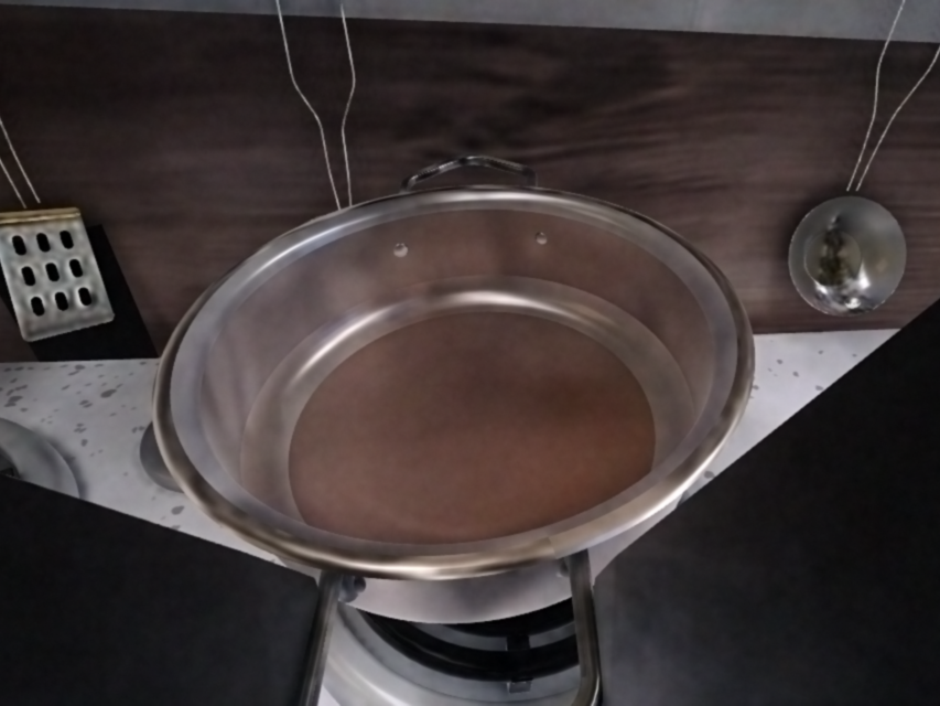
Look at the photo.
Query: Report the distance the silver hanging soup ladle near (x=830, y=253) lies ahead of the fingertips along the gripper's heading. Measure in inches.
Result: Approx. 7.8 in.
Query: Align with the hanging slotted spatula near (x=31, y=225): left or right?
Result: Left, as far as I can tell.
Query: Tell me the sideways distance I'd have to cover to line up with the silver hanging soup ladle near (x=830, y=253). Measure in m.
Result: 0.140 m right, more or less.
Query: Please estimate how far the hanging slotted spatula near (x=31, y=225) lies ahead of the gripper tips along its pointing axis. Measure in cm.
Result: Roughly 14.6 cm ahead of the tips.
